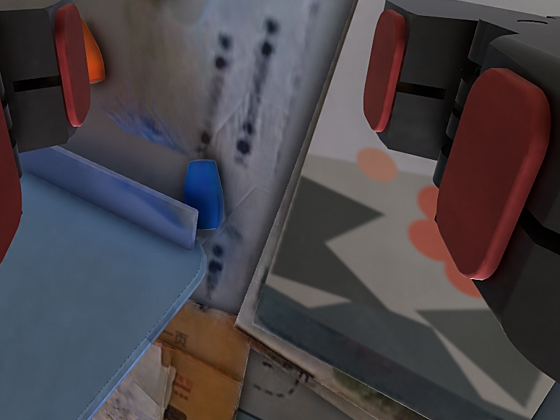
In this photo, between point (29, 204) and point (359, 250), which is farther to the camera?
point (29, 204)

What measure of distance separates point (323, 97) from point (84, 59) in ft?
0.464

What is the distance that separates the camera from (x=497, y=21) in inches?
4.22

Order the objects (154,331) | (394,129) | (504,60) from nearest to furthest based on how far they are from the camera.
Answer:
(504,60) → (394,129) → (154,331)

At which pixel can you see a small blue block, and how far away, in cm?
(209,190), 28.4 cm

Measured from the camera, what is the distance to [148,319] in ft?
0.792

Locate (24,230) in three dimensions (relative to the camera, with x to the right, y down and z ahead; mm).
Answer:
(-163, 13, 268)

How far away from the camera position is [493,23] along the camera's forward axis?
0.342 ft

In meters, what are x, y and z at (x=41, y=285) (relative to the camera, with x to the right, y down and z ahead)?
(-0.136, 0.043, 0.240)

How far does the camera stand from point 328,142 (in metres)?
0.251

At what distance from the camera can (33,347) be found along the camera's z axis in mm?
212

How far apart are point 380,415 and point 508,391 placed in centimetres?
7.2

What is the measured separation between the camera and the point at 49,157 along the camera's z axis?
0.293 metres

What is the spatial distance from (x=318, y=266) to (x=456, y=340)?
0.081 meters

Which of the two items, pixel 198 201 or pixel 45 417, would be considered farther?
pixel 198 201

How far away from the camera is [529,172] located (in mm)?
71

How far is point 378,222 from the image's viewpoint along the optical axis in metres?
0.253

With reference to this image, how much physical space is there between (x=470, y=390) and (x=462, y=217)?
20.8 centimetres
